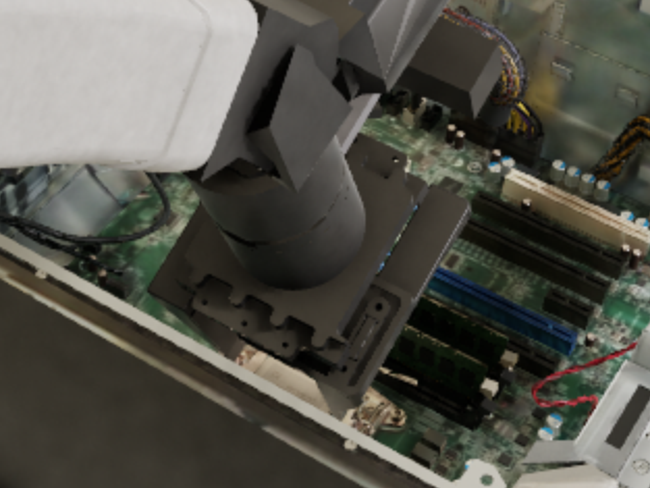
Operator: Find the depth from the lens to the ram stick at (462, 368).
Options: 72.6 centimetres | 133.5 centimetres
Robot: 72.6 centimetres
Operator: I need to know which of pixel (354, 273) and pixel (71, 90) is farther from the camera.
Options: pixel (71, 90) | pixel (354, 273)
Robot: pixel (354, 273)
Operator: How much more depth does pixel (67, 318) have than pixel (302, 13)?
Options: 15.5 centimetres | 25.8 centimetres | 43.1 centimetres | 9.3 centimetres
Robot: 9.3 centimetres
